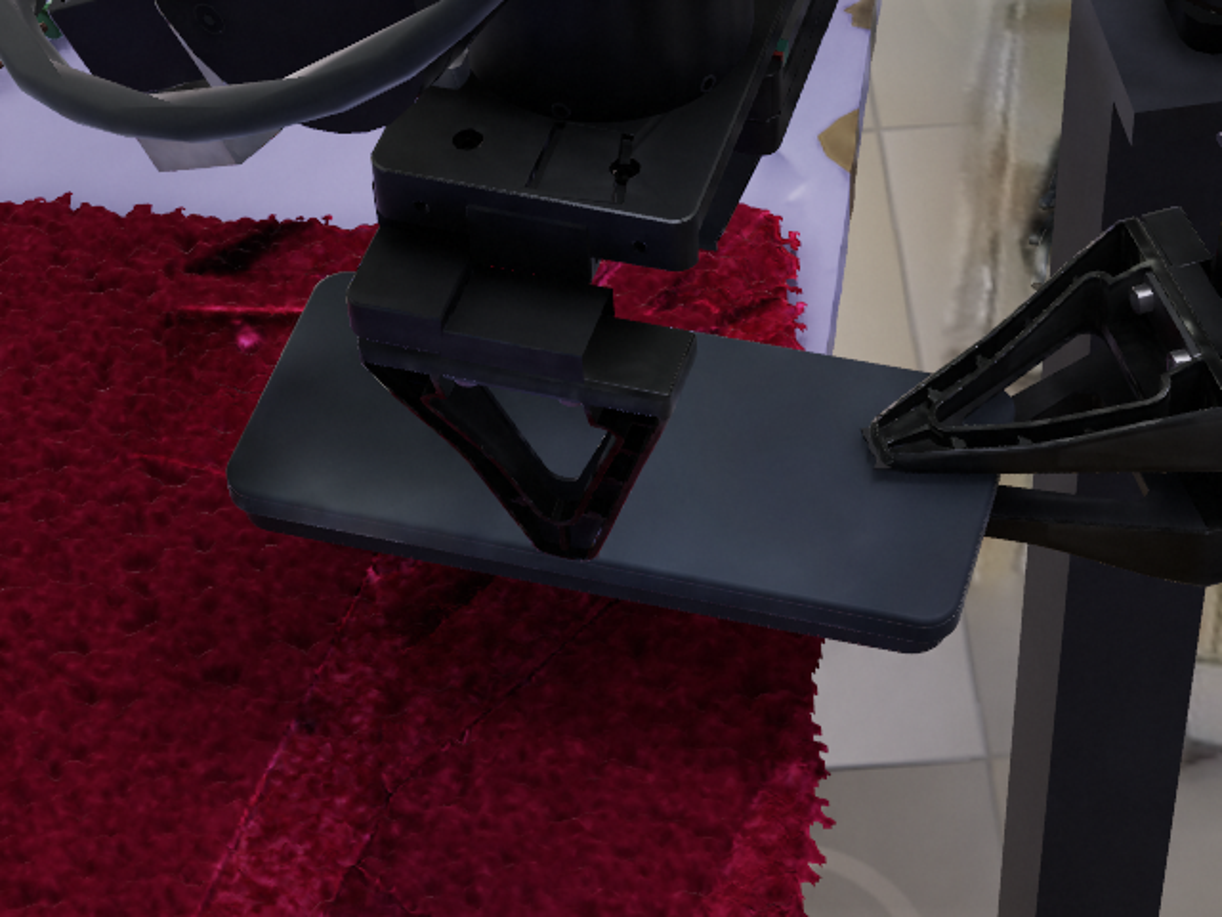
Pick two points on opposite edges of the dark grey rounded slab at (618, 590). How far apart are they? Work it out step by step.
True size: about 15.3 cm
Opposite edges: (252, 523), (933, 649)
Size in the image = sqrt((933 - 252)^2 + (649 - 523)^2) = 693 px
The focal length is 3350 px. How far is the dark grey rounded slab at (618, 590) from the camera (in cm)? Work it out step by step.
Depth = focal length * true size / size in the image = 3350 * 15.3 / 693 = 74.0 cm
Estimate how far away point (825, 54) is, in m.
0.924
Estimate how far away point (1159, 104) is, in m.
0.888
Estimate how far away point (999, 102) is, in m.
2.217
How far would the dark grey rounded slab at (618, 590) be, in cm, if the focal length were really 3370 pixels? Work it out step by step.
Depth = focal length * true size / size in the image = 3370 * 15.3 / 693 = 74.4 cm
